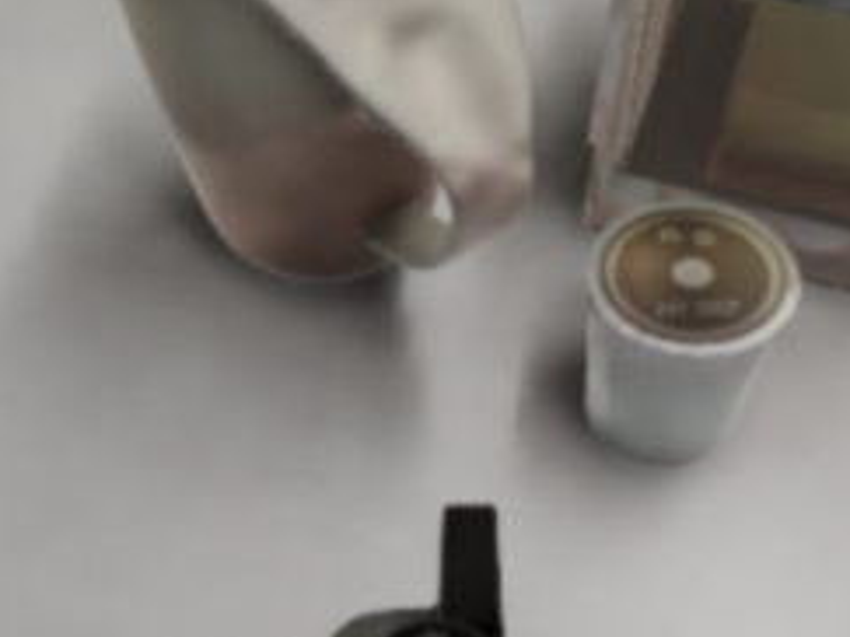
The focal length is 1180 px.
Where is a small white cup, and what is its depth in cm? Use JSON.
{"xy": [662, 362], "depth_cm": 24.6}
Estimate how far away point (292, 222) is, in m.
0.28
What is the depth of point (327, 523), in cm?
26.8
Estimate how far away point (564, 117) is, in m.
0.35
